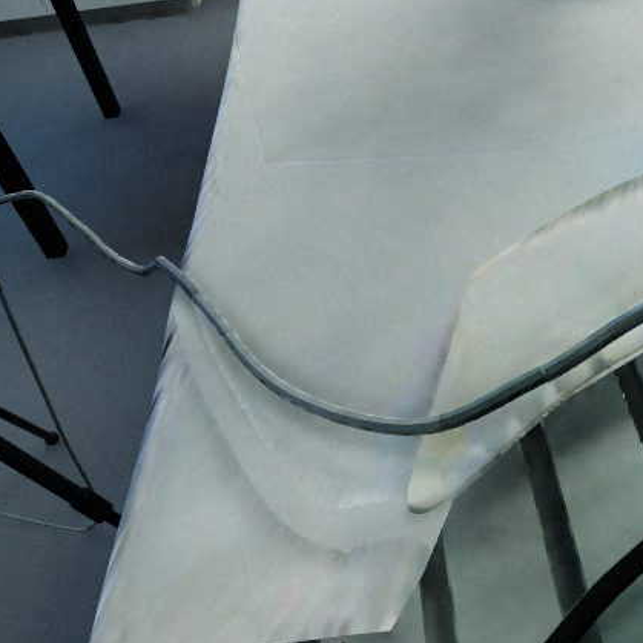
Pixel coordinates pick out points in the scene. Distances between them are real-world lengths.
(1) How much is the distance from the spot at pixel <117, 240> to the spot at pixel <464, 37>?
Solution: Approximately 1.276 m.
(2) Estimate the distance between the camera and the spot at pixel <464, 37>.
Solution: Approximately 0.427 m.
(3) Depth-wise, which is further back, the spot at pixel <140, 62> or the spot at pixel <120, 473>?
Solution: The spot at pixel <140, 62>.
